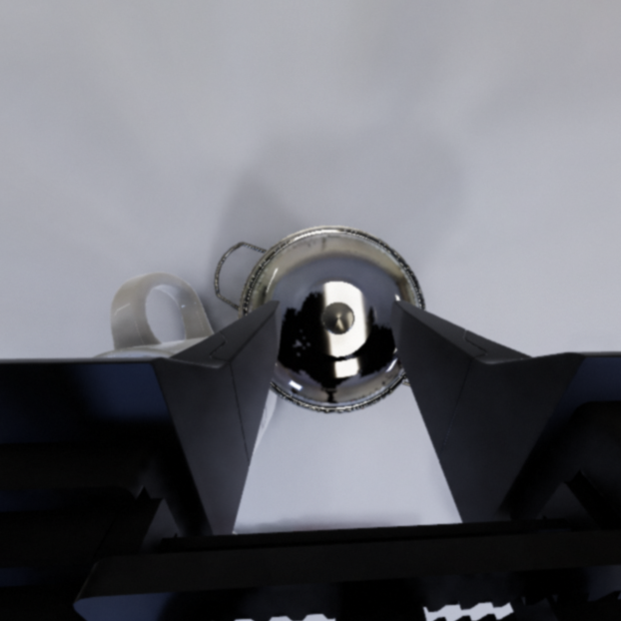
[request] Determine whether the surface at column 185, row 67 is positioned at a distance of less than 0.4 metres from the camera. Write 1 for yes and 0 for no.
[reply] 1
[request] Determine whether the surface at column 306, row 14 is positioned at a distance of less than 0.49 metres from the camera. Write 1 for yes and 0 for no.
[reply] 1
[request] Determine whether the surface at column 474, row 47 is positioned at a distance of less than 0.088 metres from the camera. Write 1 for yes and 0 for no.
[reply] 0
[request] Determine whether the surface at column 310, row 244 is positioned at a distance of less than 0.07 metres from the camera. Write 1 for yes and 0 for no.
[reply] 0
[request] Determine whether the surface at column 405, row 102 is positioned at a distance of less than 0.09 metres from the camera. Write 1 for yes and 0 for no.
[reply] 0
